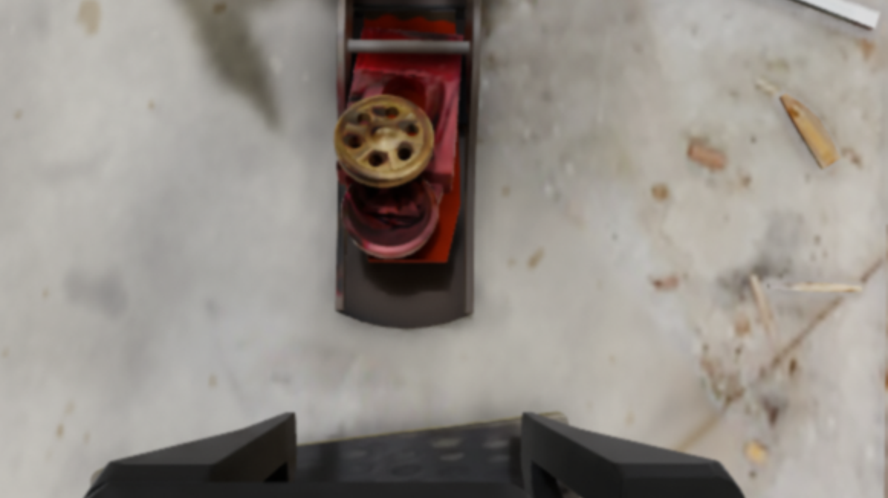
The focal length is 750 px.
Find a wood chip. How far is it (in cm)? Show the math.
Position in the image: (813, 142)
Opposite edges: (790, 96), (832, 163)
Size in the image = √((832 - 790)² + (163 - 96)²) = 79 px
Physical size ≈ 2.9 cm
Distance from the camera = focal length × physical size / size in the image = 750 × 2.9 / 79 = 27.5 cm
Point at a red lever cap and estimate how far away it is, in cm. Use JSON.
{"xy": [407, 171], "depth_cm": 21.6}
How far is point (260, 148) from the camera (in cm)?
28.3
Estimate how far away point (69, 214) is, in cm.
27.9
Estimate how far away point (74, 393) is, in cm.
26.9
